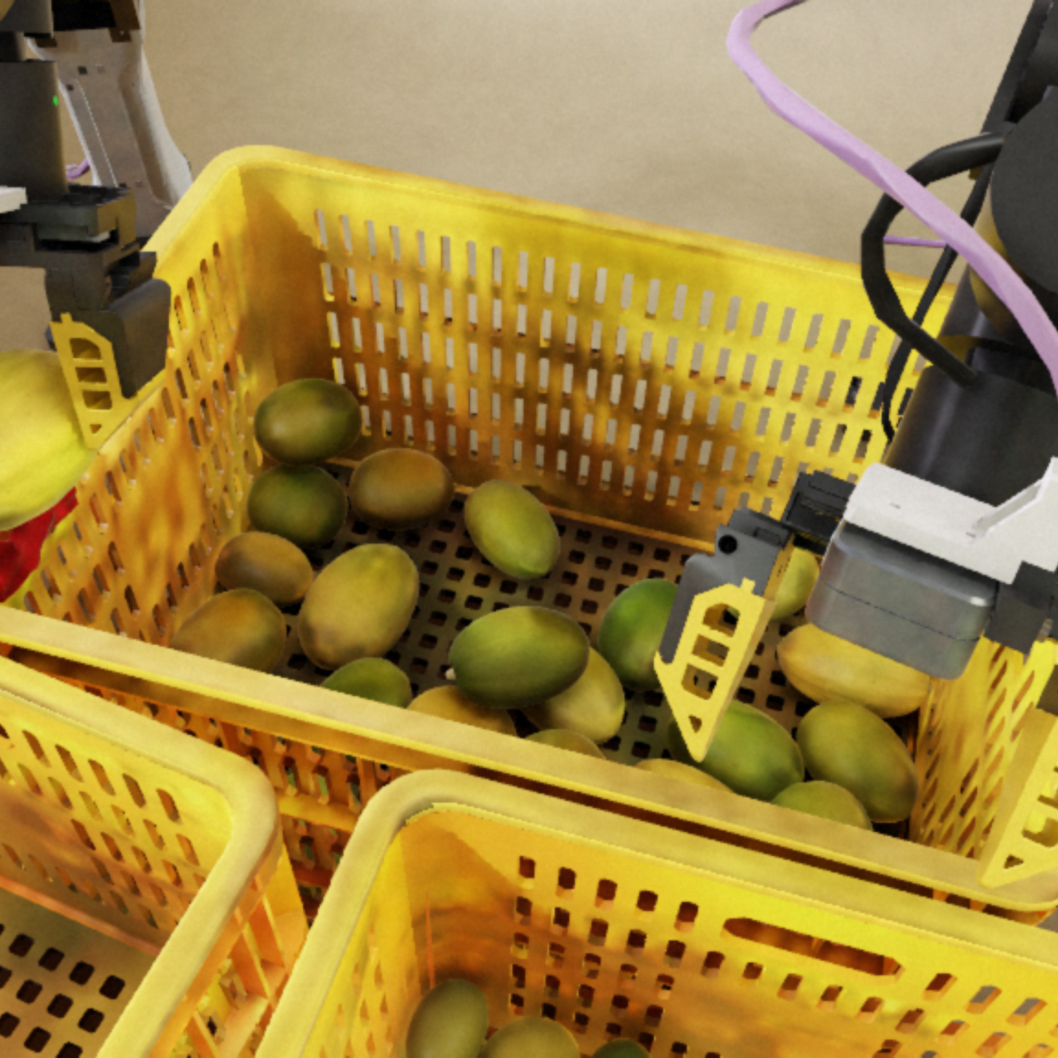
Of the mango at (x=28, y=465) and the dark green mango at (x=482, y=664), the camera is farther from the dark green mango.
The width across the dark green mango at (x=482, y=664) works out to 8.1cm.
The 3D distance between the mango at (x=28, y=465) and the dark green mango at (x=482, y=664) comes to 29.3cm.
